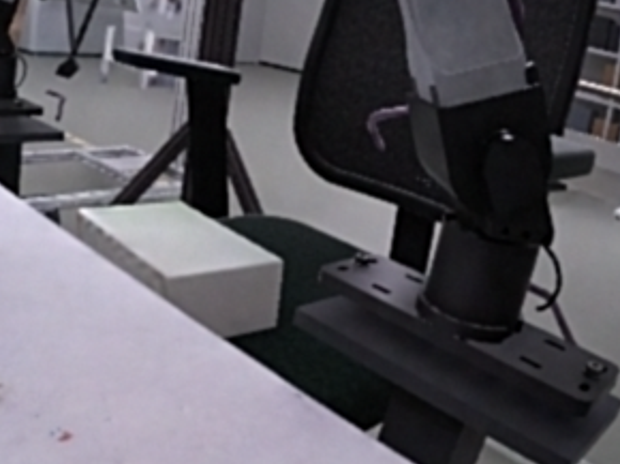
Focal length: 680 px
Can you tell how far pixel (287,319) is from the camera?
29.5 in
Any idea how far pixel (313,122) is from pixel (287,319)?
18.3 in
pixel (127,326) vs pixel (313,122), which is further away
pixel (313,122)
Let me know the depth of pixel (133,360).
14.7 in
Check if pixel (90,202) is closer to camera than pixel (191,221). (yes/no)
no
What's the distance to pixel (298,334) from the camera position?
28.3 in
